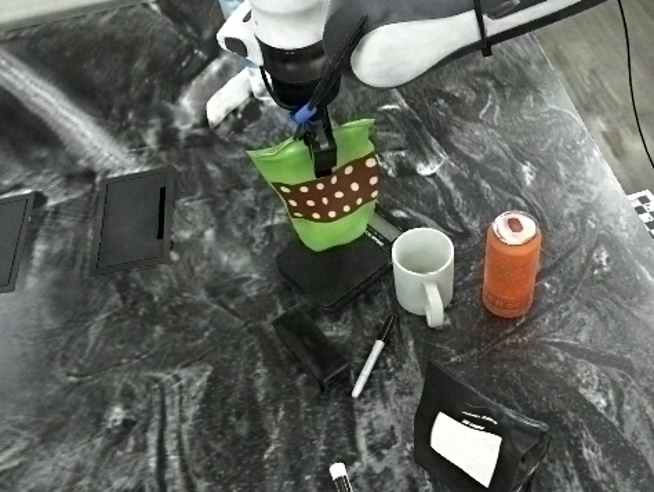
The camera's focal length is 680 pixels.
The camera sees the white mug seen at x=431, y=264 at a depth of nine hundred eighty-one millimetres.
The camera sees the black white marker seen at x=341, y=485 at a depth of eight hundred millimetres.
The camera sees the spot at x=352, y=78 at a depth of five hundred seventy-eight millimetres.
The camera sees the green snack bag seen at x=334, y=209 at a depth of nine hundred four millimetres.
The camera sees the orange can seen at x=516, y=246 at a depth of eight hundred nineteen millimetres.
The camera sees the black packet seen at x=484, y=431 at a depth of six hundred seventy-nine millimetres.
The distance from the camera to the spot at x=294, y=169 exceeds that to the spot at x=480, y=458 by one hundred forty-four millimetres.
